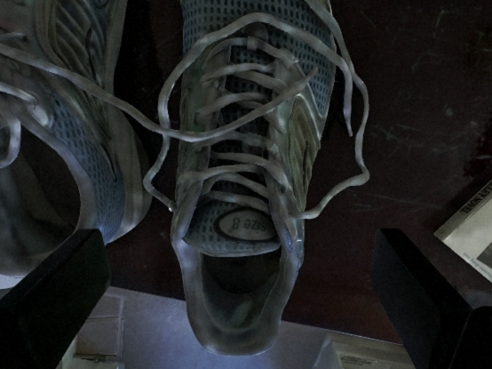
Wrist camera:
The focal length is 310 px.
how far in front of the tool tip is the surface at (59, 85), along the approach
52 millimeters

how far in front of the tool tip is the surface at (294, 298), along the approach
139 millimeters

how far in front of the tool tip is the surface at (464, 161), along the approach
143 millimeters

sideways move needed to align with the surface at (464, 161)?
right: 175 millimeters

